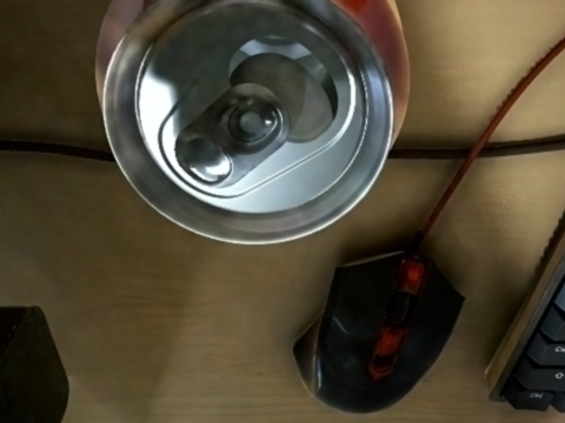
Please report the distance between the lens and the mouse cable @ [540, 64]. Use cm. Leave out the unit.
21.1
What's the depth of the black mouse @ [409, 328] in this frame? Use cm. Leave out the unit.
26.0
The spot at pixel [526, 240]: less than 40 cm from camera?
yep
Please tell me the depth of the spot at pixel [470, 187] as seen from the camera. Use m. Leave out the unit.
0.248
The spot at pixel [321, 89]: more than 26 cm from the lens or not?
nope
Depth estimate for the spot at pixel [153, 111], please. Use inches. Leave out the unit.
4.1
